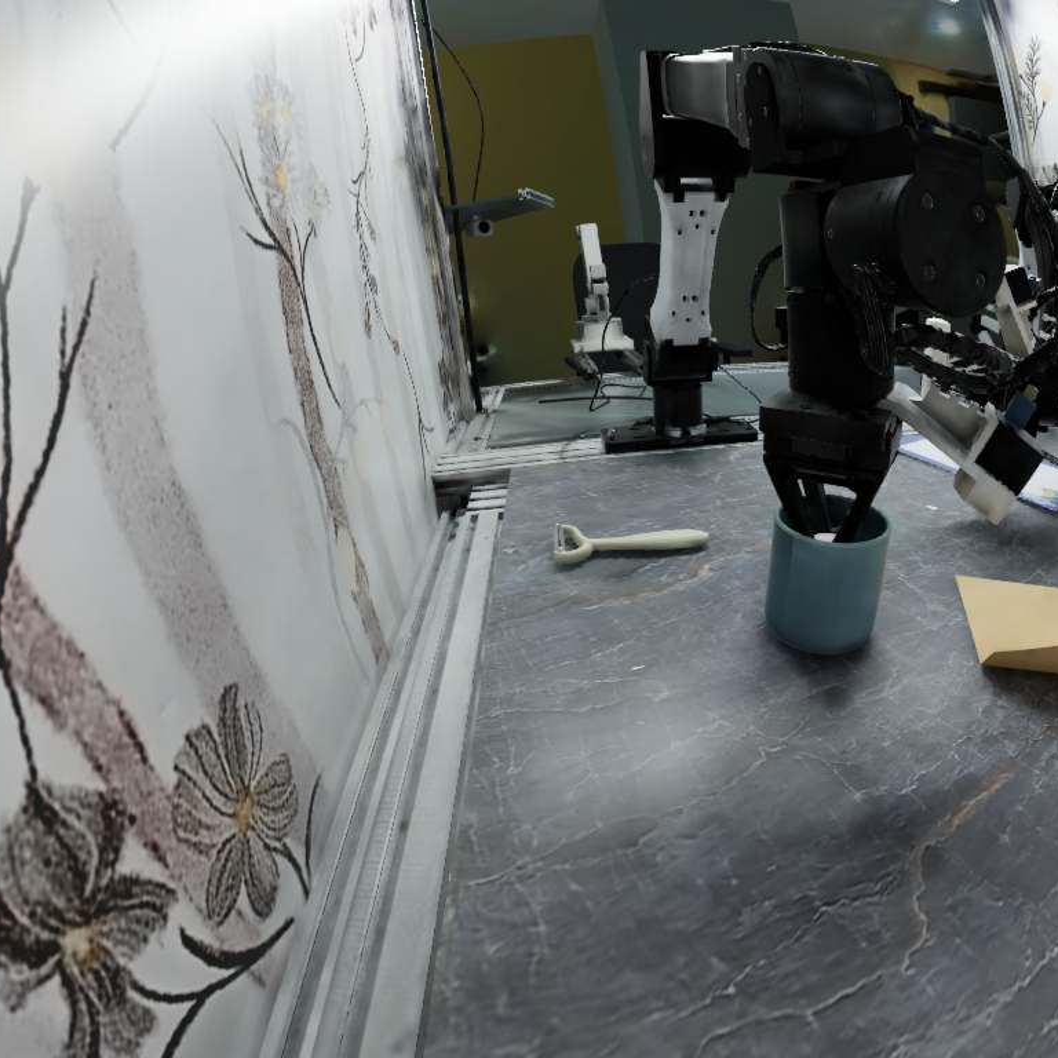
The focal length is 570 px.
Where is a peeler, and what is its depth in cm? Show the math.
Location: (580, 554)
Endpoints: (553, 543), (677, 548)
Size in the image = sqrt((677 - 553)^2 + (548 - 543)^2) = 124 px
Physical size: about 10.0 cm
Distance from the camera = focal length * physical size / size in the image = 570 * 10.0 / 124 = 46.0 cm
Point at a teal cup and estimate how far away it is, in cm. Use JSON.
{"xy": [802, 595], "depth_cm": 28.3}
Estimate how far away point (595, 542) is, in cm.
44.9
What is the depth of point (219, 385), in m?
0.24
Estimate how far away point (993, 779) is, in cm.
17.5
